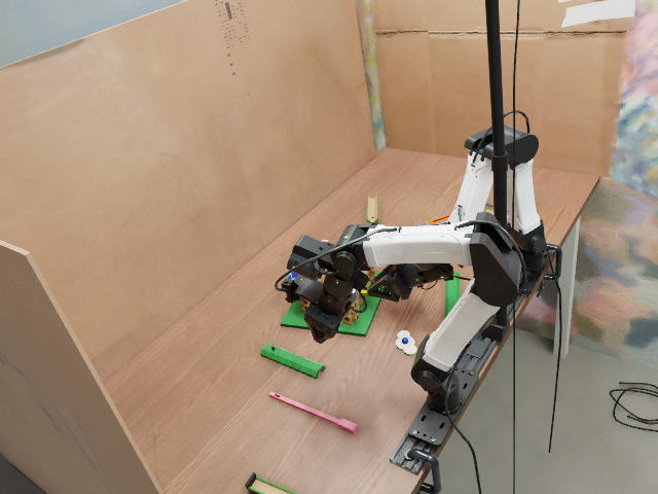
The trough at x=276, y=354 — depth, in meters? Return JSON. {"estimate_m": 1.36}
Let me know the depth of point x=200, y=488. In meters, please. Return JSON. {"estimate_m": 1.11}
Between point x=79, y=366 and the pole at x=345, y=425, which is further from where the shot was taken? Return JSON. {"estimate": "pole at x=345, y=425"}
